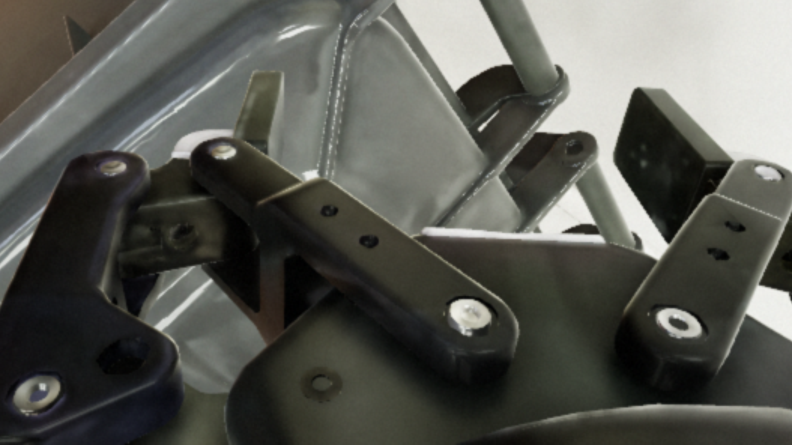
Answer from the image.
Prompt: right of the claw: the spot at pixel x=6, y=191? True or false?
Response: false

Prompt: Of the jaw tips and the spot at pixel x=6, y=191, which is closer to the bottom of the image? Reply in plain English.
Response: The spot at pixel x=6, y=191 is nearer the bottom of the image than the jaw tips.

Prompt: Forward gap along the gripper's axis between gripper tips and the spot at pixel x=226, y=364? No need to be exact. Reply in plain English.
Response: That'd be 10 cm.

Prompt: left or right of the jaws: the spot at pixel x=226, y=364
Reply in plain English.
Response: Going by the photo, left.

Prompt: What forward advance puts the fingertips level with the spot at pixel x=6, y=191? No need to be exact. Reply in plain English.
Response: 11 cm or so.

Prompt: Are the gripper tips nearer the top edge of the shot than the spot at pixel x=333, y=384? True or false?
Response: True.

